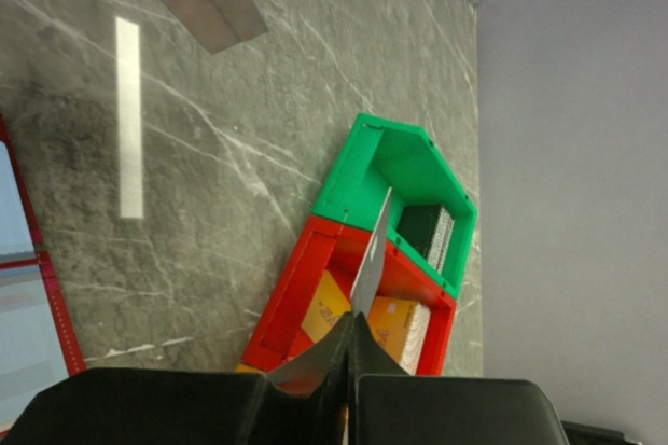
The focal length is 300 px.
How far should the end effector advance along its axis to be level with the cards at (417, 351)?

approximately 7.4 centimeters

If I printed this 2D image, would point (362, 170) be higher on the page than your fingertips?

yes

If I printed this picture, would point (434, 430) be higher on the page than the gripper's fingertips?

no

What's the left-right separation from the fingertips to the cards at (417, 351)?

5.2 centimeters to the right

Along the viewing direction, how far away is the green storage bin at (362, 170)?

approximately 27.2 centimeters

